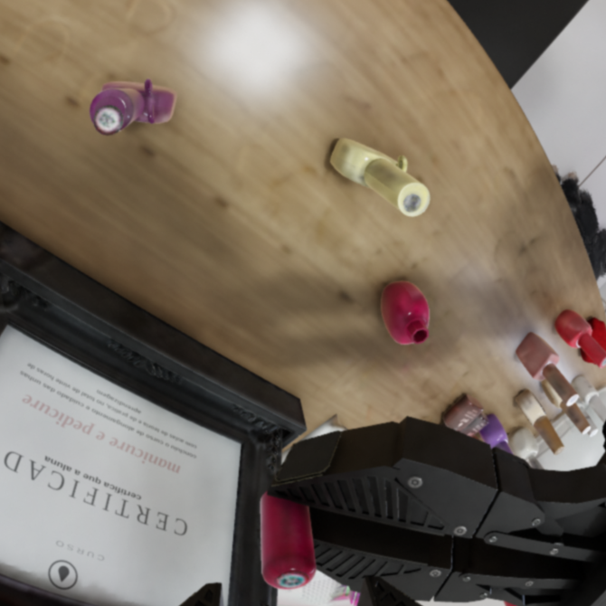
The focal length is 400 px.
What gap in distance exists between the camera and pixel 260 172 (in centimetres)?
23.2

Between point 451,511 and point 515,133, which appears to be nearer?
point 451,511

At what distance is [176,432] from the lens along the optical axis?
0.250m

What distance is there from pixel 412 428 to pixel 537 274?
0.261 meters

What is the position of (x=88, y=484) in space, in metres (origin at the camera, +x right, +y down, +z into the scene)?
(-0.117, 0.100, 0.183)

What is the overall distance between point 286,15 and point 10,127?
0.174 meters

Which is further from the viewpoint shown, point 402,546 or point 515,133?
point 515,133

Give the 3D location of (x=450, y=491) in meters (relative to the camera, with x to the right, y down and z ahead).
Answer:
(0.048, 0.058, 0.111)

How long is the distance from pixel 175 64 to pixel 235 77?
0.035 metres

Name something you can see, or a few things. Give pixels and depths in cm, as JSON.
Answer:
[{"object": "square pink polish bottle", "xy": [539, 359], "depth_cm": 32.8}, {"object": "coral red polish bottle", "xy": [572, 326], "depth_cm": 32.5}, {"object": "hot pink polish bottle", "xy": [402, 326], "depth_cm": 26.6}]

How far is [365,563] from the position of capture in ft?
0.428

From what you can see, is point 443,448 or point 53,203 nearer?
point 443,448

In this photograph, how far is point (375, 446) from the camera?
127 millimetres

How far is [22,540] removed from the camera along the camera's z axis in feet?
0.450

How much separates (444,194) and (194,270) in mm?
177

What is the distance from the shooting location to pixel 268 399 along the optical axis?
0.300 meters

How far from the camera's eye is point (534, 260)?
1.003 feet

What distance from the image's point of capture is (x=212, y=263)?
0.258m
